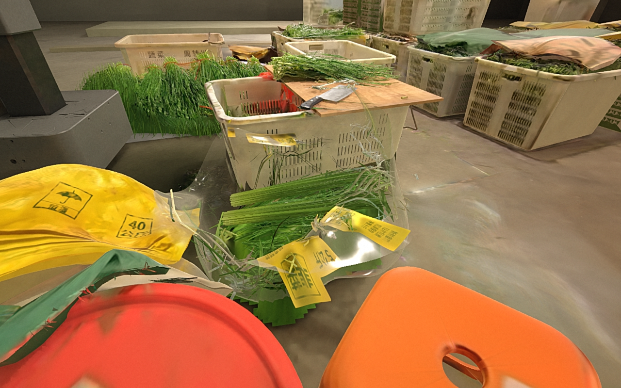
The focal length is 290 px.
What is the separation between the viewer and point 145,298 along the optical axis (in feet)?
0.932

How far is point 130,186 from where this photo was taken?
0.525m

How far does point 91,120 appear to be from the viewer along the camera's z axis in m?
0.992

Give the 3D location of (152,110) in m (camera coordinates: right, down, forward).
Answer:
(-0.807, -0.426, 1.463)

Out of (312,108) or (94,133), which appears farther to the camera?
(94,133)

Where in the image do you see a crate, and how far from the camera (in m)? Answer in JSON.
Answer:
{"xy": [574, 79], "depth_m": 1.150}

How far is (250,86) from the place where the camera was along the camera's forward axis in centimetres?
112.4

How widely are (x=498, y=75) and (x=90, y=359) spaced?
1.751 meters

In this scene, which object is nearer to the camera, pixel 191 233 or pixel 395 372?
pixel 395 372

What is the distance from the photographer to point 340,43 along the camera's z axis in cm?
201.8

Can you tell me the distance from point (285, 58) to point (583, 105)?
1.407 meters

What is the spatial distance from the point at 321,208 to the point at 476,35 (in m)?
1.701

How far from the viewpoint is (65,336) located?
0.841ft

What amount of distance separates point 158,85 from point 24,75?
71.3 cm

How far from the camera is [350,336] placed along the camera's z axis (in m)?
0.340

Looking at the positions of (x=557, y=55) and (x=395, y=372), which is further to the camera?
(x=557, y=55)

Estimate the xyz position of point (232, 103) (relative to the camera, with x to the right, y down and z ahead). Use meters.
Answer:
(-0.306, -0.357, 1.128)

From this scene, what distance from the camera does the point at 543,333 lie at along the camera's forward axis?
337 millimetres
